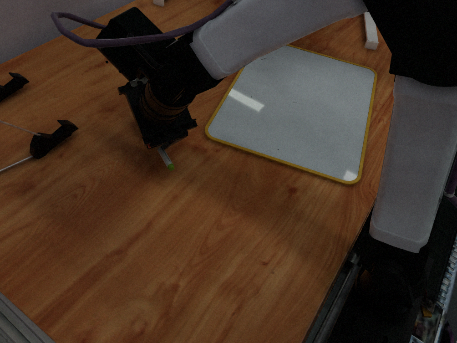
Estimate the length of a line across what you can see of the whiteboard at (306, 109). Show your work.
Physical size ~ 28.1 cm
Edges: (230, 84), (368, 130)
Size in the image = sqrt((368 - 230)**2 + (130 - 84)**2) = 145 px
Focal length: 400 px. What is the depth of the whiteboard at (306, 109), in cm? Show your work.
Depth = focal length * physical size / size in the image = 400 * 28.1 / 145 = 77.5 cm
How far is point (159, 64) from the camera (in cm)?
41.7
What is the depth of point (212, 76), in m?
0.393
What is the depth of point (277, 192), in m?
0.629
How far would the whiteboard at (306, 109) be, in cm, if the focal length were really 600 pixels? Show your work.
Depth = focal length * physical size / size in the image = 600 * 28.1 / 145 = 116.3 cm
